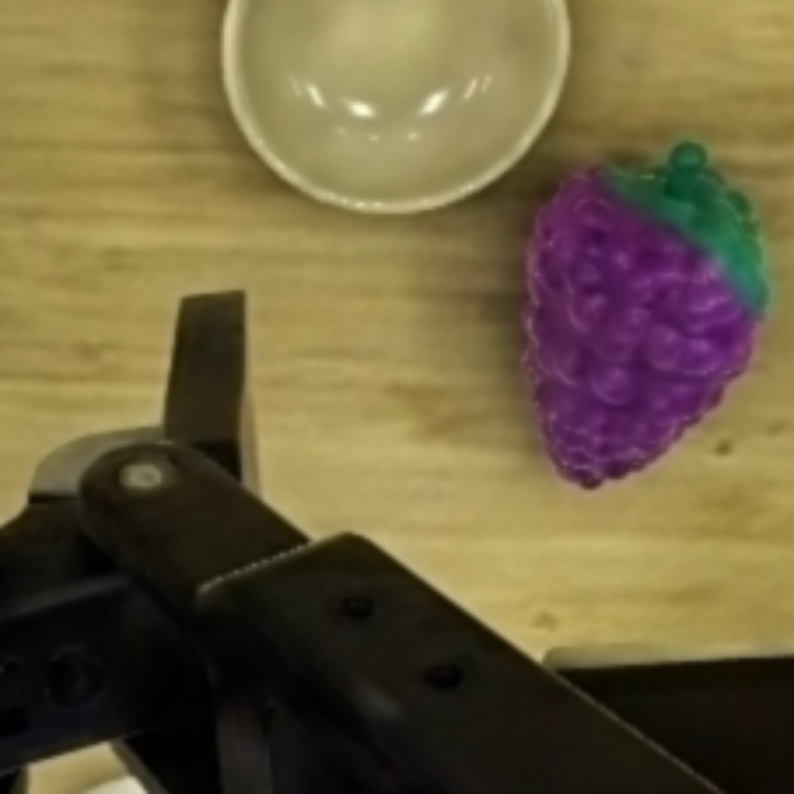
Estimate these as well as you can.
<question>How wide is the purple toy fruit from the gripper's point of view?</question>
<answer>49 millimetres</answer>
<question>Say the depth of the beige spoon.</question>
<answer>299 millimetres</answer>
